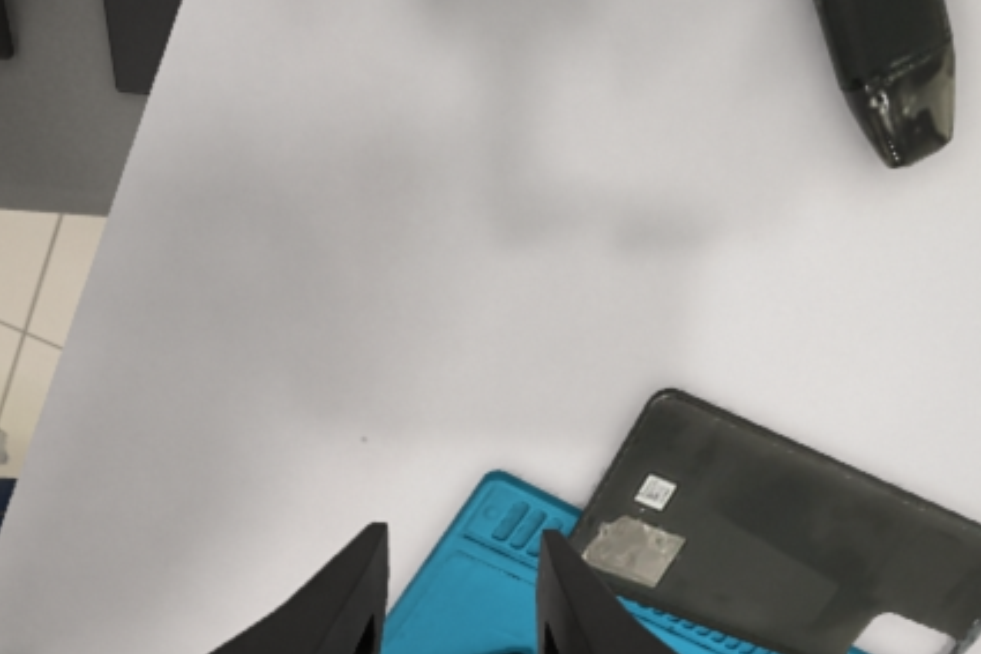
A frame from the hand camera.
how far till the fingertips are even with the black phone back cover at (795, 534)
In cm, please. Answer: 7.9 cm.
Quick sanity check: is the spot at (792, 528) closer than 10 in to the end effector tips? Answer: Yes.
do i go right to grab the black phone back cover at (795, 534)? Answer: Yes.
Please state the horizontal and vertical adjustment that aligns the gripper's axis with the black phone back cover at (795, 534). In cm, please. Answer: Right: 10.2 cm and down: 6.3 cm.
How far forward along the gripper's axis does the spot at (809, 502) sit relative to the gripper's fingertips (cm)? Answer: 7.9 cm.
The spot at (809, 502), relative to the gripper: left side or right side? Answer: Right.
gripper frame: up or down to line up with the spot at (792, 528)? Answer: Down.
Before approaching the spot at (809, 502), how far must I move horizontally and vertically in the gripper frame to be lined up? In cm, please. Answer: Right: 10.5 cm and down: 5.1 cm.
